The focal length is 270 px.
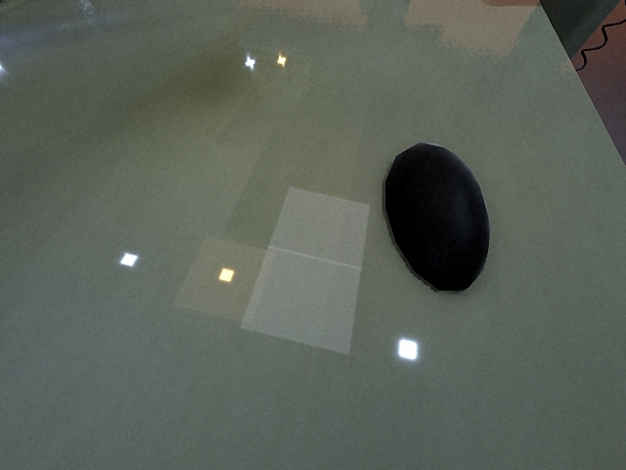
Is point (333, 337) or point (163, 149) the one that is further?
point (163, 149)

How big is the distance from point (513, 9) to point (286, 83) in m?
0.358

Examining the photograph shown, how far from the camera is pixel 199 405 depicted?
110 mm

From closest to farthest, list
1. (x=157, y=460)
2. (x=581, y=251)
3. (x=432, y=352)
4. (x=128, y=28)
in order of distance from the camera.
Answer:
(x=157, y=460) < (x=432, y=352) < (x=581, y=251) < (x=128, y=28)

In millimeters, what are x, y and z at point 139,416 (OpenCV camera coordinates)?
(-68, 71, 106)

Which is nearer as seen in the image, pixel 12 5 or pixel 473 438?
pixel 473 438

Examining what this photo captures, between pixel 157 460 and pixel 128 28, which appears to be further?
pixel 128 28

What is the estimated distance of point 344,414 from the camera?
112mm

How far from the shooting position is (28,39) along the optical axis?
229 mm

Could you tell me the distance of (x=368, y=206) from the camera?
6.64 inches

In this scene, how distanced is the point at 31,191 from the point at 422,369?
229 millimetres

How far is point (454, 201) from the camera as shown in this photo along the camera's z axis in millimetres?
139

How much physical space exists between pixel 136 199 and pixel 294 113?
0.413ft

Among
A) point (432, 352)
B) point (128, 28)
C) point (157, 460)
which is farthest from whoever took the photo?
point (128, 28)

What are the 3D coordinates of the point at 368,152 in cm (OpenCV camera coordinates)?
(4.0, -5.9, 19.3)

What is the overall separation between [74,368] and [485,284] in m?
0.199

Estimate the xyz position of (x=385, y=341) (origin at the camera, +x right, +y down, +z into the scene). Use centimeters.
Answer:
(3.5, 5.1, 12.8)

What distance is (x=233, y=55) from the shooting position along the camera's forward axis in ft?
0.796

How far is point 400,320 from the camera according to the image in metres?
0.134

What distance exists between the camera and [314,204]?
166mm

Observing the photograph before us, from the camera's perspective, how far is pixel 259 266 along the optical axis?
14.2 centimetres

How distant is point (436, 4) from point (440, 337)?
41.3cm

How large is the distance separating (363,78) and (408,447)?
0.261 m
